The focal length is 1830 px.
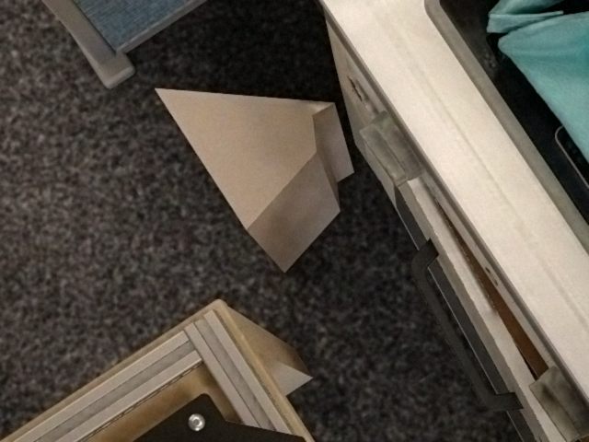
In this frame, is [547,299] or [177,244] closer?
[547,299]

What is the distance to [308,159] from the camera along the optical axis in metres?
1.21

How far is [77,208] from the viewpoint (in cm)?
155.5

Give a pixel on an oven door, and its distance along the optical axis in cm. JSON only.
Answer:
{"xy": [477, 307], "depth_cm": 109.1}

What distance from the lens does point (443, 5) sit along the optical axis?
3.311 feet

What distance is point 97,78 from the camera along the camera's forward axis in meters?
1.57

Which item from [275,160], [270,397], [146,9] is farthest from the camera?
[146,9]

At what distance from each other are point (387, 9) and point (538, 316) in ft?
0.62

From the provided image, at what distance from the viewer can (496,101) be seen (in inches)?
39.39

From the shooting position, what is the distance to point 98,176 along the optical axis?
155.7 centimetres

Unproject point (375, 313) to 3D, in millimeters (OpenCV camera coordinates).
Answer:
(67, 77, 1527)

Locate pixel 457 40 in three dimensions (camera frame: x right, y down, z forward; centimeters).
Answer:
(9.0, -9.9, 100.6)

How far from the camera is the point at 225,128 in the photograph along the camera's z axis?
1.22 metres

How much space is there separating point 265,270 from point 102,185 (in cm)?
15.7

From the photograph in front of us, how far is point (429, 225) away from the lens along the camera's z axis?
111.5 cm

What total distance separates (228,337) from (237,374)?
2.1 centimetres

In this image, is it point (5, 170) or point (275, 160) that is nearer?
point (275, 160)

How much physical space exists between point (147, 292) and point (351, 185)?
19.4 cm
